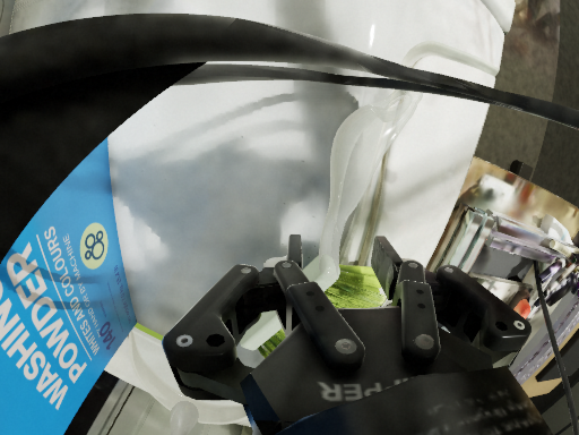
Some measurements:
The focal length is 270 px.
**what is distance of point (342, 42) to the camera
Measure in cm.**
14.4 cm

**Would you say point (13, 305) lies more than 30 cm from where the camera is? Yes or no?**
no

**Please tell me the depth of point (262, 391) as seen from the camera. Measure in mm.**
62 mm

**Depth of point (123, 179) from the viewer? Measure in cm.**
20.3 cm

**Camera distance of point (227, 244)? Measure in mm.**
215 mm

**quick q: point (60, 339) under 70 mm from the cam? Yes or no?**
no

